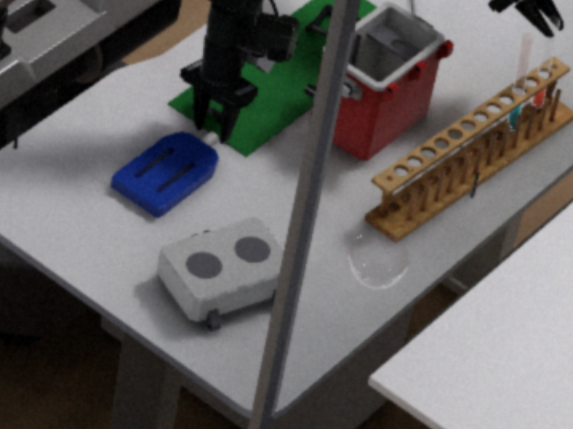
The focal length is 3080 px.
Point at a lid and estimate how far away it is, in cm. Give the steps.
Pixel: (221, 255)
Endpoints: (208, 230), (238, 311)
Size in pixels = sqrt((238 - 208)^2 + (311 - 230)^2) = 86 px
Real size ≈ 12.3 cm
Distance from the camera = focal length * real size / size in pixels = 3080 * 12.3 / 86 = 440.5 cm
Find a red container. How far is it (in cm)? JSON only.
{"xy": [360, 114], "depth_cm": 441.1}
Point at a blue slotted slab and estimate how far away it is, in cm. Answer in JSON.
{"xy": [164, 165], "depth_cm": 436.5}
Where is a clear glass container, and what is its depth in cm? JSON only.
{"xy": [373, 252], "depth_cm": 432.3}
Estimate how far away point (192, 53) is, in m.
4.568
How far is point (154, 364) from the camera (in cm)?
434.3
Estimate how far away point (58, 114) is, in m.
4.432
